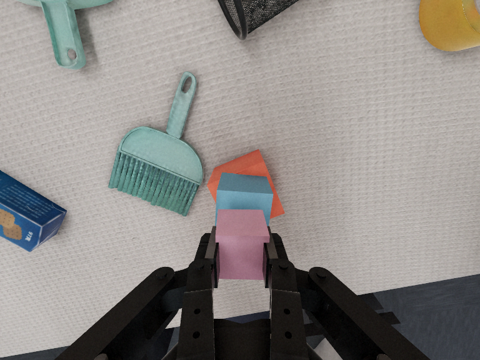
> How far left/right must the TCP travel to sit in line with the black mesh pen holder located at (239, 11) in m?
left 0.001 m
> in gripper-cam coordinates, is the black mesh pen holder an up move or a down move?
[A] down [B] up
B
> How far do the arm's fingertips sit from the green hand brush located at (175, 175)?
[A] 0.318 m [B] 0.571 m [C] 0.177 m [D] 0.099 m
C
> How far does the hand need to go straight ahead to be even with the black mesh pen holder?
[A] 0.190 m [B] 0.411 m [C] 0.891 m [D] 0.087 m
D
